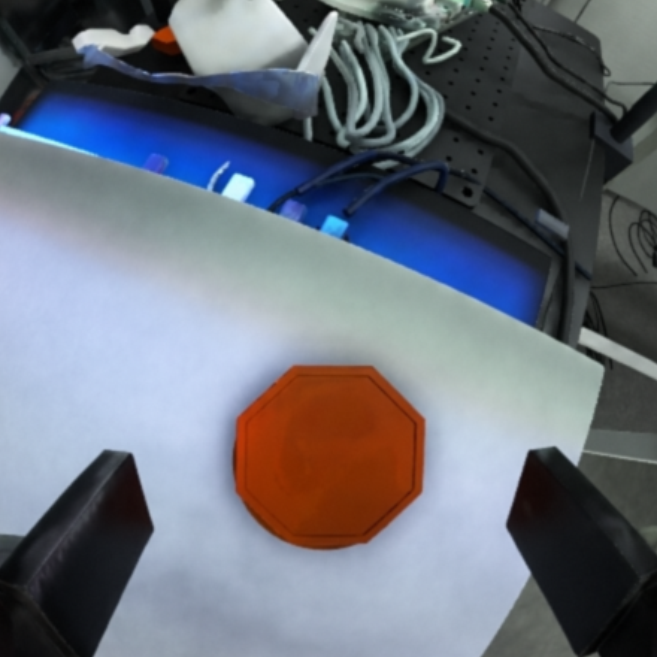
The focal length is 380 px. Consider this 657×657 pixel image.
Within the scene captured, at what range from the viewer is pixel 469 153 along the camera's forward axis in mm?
301

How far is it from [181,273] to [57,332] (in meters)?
0.064

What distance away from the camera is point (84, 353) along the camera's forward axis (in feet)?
0.438

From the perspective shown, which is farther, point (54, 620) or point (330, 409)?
point (330, 409)

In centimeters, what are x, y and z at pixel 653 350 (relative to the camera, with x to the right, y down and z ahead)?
(133.3, 9.0, 114.6)

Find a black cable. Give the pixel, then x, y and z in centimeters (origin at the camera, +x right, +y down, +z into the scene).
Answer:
(602,106), at (32.0, -25.6, 30.3)

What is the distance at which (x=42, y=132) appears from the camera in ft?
0.671

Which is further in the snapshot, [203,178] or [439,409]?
[203,178]

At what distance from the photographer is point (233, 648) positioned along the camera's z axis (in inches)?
4.51

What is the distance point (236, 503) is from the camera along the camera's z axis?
12.7cm

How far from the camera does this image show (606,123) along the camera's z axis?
32.5 centimetres

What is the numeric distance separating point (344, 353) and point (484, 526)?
0.091 metres

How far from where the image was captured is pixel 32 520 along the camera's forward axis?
11.9 cm

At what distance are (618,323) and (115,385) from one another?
1580 mm

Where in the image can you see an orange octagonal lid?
(345, 465)

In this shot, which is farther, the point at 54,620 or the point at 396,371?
the point at 396,371

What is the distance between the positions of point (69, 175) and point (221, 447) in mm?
152

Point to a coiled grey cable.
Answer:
(436, 102)

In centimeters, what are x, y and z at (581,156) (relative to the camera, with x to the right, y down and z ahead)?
(28.4, -19.1, 32.5)

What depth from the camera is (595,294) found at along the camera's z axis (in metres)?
1.169
